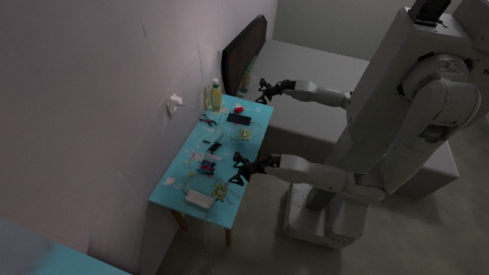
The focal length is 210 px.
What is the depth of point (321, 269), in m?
1.646
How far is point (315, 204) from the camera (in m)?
1.594
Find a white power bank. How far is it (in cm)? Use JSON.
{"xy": [194, 198], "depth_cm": 115.1}
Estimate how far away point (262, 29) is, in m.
2.498
